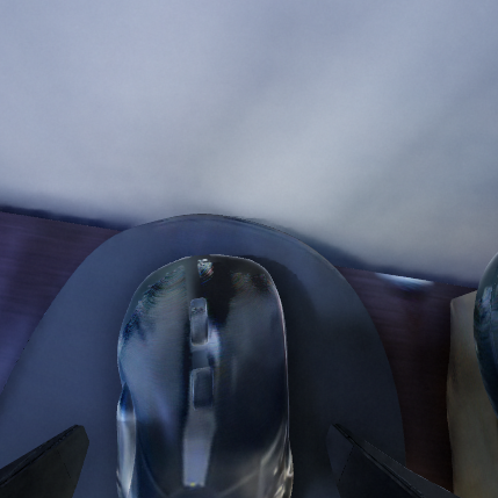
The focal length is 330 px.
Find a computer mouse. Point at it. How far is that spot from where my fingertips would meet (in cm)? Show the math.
Where the fingertips would meet: at (205, 420), depth: about 11.4 cm
Computer mouse: at (196, 448), depth: about 10.3 cm
Forward = object depth - fingertip depth = 10.3 - 11.4 = -1.1 cm
Right of the fingertips: about -0.2 cm
Down from the fingertips: about 0.4 cm
Straight-line distance = sqrt(forward^2 + right^2 + down^2) = sqrt((-1.1)^2 + (-0.2)^2 + 0.4^2) = 1.2 cm
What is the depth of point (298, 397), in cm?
14.4
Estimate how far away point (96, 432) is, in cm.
14.0
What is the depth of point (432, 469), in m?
0.14
